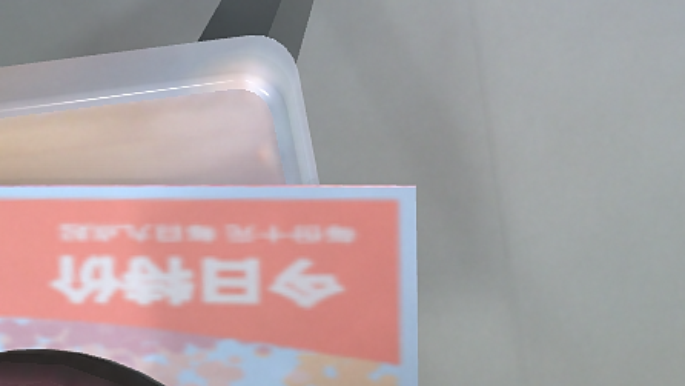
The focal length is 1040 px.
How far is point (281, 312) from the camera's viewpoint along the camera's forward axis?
19.4cm

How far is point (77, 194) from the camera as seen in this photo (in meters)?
0.185

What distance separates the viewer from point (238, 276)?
191 millimetres

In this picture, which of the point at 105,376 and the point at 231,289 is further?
the point at 231,289

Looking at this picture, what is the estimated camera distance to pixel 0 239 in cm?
19.0

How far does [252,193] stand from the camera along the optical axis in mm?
183

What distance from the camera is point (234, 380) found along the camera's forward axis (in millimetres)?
201

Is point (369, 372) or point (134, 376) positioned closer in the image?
point (134, 376)

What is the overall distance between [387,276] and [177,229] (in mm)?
39

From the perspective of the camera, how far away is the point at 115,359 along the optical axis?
0.200 meters

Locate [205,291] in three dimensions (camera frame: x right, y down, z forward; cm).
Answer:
(-2.5, 1.8, 19.3)

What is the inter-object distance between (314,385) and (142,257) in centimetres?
4.1

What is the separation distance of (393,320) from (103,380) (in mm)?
124

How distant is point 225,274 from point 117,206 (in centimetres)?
2.3

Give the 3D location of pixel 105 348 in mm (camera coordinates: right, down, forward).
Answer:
(-45, 29, 199)

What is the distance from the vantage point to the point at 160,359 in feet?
0.655

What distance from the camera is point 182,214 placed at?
186mm

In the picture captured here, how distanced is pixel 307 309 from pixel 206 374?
25 mm

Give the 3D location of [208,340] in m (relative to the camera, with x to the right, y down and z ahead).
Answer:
(-0.025, 0.028, 0.197)
